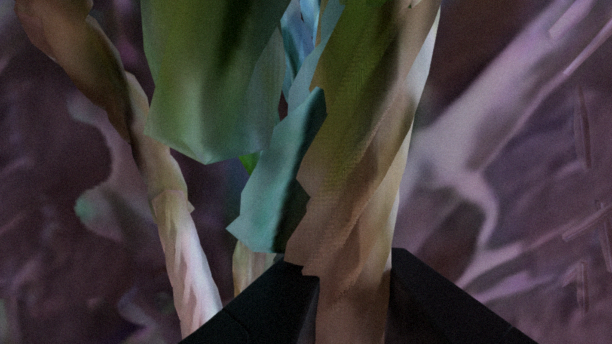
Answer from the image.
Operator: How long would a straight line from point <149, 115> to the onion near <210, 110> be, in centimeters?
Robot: ~0.9 centimeters
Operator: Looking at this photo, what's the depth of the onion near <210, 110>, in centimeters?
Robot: ~8.9 centimeters
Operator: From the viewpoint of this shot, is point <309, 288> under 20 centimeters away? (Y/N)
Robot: Y
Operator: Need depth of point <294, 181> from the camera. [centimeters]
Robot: ~9.3 centimeters
